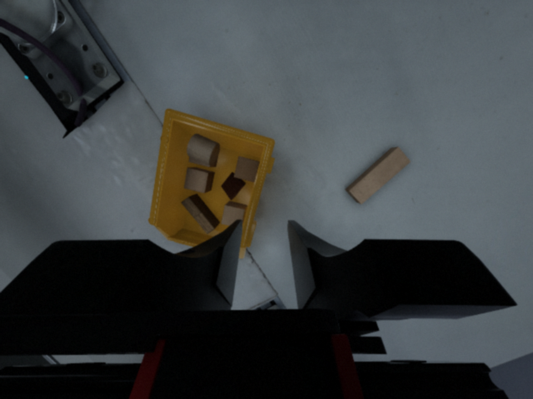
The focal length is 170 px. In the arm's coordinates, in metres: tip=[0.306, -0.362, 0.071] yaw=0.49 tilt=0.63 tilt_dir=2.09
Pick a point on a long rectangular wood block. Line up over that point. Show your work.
Long rectangular wood block: at (378, 179)
Going straight down, the gripper lands at: (266, 196)
Error right in the image ≈ 0.165 m
Error up in the image ≈ 0.027 m
Image right, in the arm's axes = (cos(yaw), sin(yaw)) = (cos(0.49), sin(0.49)) = (0.882, 0.471)
Image up, in the arm's axes = (-sin(yaw), cos(yaw)) = (-0.471, 0.882)
Move = error right * image right + error up * image up = 0.165 * (0.882, 0.471) + 0.027 * (-0.471, 0.882) = (0.133, 0.102) m
Goal = tip + move = (0.306, -0.362) + (0.133, 0.102) = (0.439, -0.260) m
Length of the move = sqrt(0.133^2 + 0.102^2) = 0.168 m
Lined up before moving (within 0.02 m)? 0.168 >= 0.02, so no
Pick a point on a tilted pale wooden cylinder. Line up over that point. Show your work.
Tilted pale wooden cylinder: at (197, 143)
Going straight down, the gripper lands at: (266, 196)
Error right in the image ≈ -0.079 m
Error up in the image ≈ 0.075 m
Image right, in the arm's axes = (cos(yaw), sin(yaw)) = (cos(0.49), sin(0.49)) = (0.882, 0.471)
Image up, in the arm's axes = (-sin(yaw), cos(yaw)) = (-0.471, 0.882)
Move = error right * image right + error up * image up = -0.079 * (0.882, 0.471) + 0.075 * (-0.471, 0.882) = (-0.105, 0.029) m
Goal = tip + move = (0.306, -0.362) + (-0.105, 0.029) = (0.201, -0.333) m
Length of the move = sqrt((-0.105)^2 + 0.029^2) = 0.109 m
Lined up before moving (within 0.02 m)? 0.109 >= 0.02, so no
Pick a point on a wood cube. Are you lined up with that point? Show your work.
Wood cube: at (200, 178)
Going straight down, the gripper lands at: (266, 196)
Error right in the image ≈ -0.092 m
Error up in the image ≈ 0.032 m
Image right, in the arm's axes = (cos(yaw), sin(yaw)) = (cos(0.49), sin(0.49)) = (0.882, 0.471)
Image up, in the arm's axes = (-sin(yaw), cos(yaw)) = (-0.471, 0.882)
Move = error right * image right + error up * image up = -0.092 * (0.882, 0.471) + 0.032 * (-0.471, 0.882) = (-0.096, -0.015) m
Goal = tip + move = (0.306, -0.362) + (-0.096, -0.015) = (0.210, -0.377) m
Length of the move = sqrt((-0.096)^2 + (-0.015)^2) = 0.097 m
Lined up (within 0.02 m)? 0.097 >= 0.02, so no
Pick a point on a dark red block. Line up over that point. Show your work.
Dark red block: at (235, 183)
Going straight down, the gripper lands at: (266, 196)
Error right in the image ≈ -0.046 m
Error up in the image ≈ 0.024 m
Image right, in the arm's axes = (cos(yaw), sin(yaw)) = (cos(0.49), sin(0.49)) = (0.882, 0.471)
Image up, in the arm's axes = (-sin(yaw), cos(yaw)) = (-0.471, 0.882)
Move = error right * image right + error up * image up = -0.046 * (0.882, 0.471) + 0.024 * (-0.471, 0.882) = (-0.052, 0.000) m
Goal = tip + move = (0.306, -0.362) + (-0.052, 0.000) = (0.254, -0.362) m
Length of the move = sqrt((-0.052)^2 + 0.000^2) = 0.052 m
Lined up before moving (within 0.02 m)? 0.052 >= 0.02, so no
